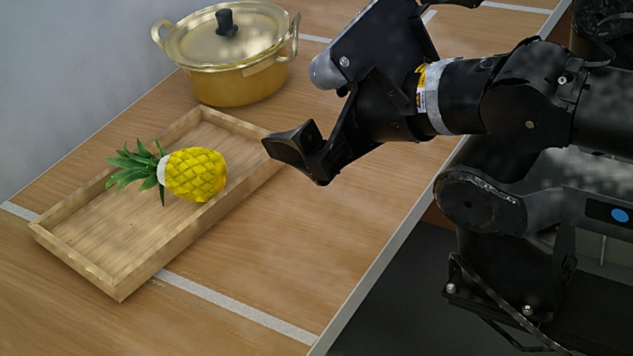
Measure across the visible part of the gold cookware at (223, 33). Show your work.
Physical size ≈ 16.6 cm
Endpoints: (164, 49), (290, 17)
Apparent size = √((290 − 164)² + (49 − 17)²) = 130 px
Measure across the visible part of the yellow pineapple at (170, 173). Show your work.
Physical size ≈ 13.4 cm
Endpoints: (103, 158), (224, 186)
Apparent size = √((224 − 103)² + (186 − 158)²) = 124 px
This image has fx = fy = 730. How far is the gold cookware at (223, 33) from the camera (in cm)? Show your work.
Distance = focal length × physical size / apparent size = 730 × 16.6 / 130 = 93.2 cm
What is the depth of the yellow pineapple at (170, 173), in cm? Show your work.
Distance = focal length × physical size / apparent size = 730 × 13.4 / 124 = 78.9 cm
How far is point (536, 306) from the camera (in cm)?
61.1
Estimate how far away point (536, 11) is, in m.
1.01
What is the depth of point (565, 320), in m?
0.62
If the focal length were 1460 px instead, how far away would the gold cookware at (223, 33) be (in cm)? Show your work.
Distance = focal length × physical size / apparent size = 1460 × 16.6 / 130 = 186.4 cm
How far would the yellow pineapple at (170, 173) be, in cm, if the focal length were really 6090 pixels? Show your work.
Distance = focal length × physical size / apparent size = 6090 × 13.4 / 124 = 658.1 cm
